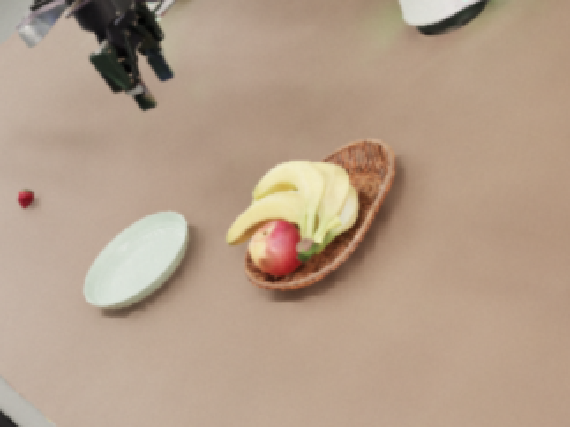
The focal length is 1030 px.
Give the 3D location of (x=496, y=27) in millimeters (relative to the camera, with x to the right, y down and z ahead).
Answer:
(335, -294, 1613)

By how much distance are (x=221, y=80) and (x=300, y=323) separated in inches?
31.88

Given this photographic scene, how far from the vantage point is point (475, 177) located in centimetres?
137.2

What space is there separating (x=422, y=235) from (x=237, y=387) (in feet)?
1.01

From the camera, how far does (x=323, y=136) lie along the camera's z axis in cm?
166.8

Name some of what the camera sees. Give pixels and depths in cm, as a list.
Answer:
- light green plate (115, 277): 170.2 cm
- red apple (269, 249): 139.0 cm

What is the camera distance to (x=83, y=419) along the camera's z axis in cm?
147.9

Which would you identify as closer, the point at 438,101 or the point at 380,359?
the point at 380,359

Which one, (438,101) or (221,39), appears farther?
(221,39)

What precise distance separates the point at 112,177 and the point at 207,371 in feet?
2.30

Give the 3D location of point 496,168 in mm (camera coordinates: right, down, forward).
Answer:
(281, -60, 1360)

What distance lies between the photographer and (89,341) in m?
1.62

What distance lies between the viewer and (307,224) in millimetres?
1363

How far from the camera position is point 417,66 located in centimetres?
166.3

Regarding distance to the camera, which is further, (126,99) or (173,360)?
(126,99)

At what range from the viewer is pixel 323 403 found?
122.8 cm

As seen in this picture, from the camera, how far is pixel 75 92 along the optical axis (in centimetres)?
244.5

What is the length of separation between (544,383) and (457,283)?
0.695 feet
